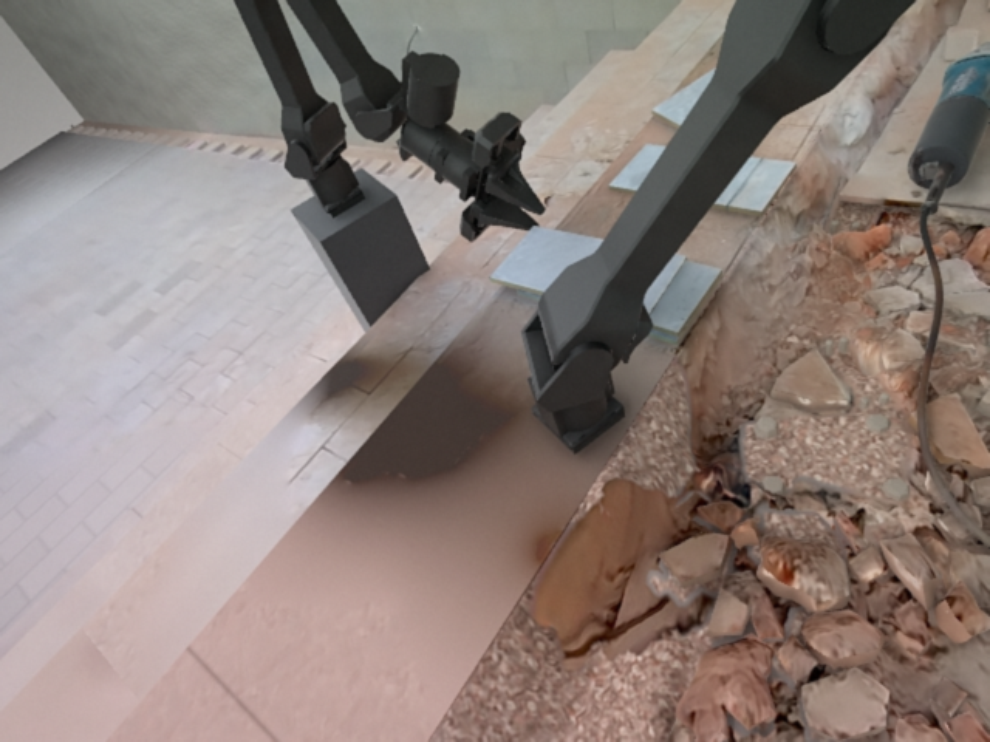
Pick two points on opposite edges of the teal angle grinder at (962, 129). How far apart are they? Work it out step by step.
Physical size: about 6.0 cm
Edge pixels: (929, 116), (981, 137)
Size in the image = sqrt((981 - 929)^2 + (137 - 116)^2) = 56 px
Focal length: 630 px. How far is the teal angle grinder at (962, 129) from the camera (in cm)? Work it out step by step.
Depth = focal length * physical size / size in the image = 630 * 6.0 / 56 = 67.5 cm
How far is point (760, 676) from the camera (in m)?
0.454
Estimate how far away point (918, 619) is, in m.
0.464
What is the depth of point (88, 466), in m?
1.971
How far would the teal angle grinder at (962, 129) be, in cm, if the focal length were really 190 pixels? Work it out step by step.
Depth = focal length * physical size / size in the image = 190 * 6.0 / 56 = 20.4 cm
